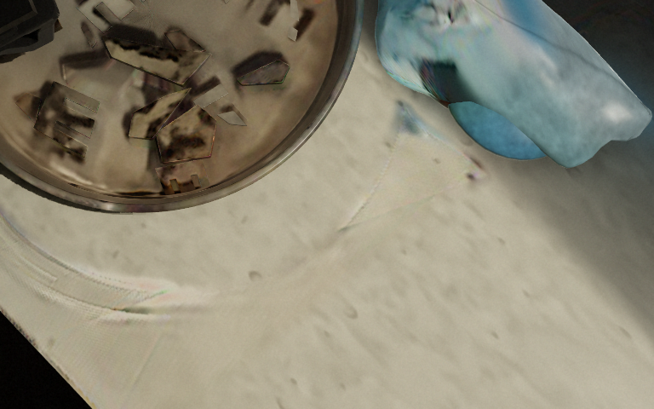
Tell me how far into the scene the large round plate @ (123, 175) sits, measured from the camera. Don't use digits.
Eighty centimetres.
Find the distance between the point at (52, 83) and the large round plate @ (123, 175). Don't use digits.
Seven centimetres.
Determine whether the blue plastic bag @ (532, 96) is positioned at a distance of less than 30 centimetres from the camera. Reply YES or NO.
NO.
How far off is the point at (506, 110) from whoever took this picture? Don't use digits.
Seventy-eight centimetres.
